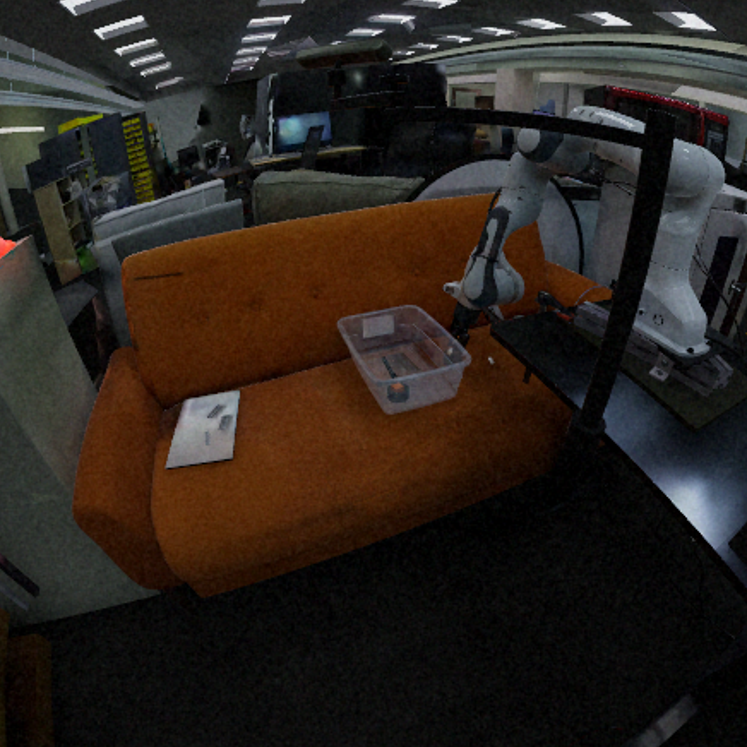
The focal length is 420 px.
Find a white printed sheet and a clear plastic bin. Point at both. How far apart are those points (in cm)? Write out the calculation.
White printed sheet: pixel (223, 442), depth ≈ 101.8 cm
Clear plastic bin: pixel (427, 377), depth ≈ 102.9 cm
Gap in the image plane ≈ 55.5 cm
Depth gap = 102.9 - 101.8 = 1.1 cm
Straight-line distance = sqrt(gap in the image plane^2 + depth gap^2) = sqrt(55.5^2 + 1.1^2) = 55.5 cm
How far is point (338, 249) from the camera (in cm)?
124.6
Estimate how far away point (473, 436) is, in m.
1.056
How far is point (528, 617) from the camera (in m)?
1.092
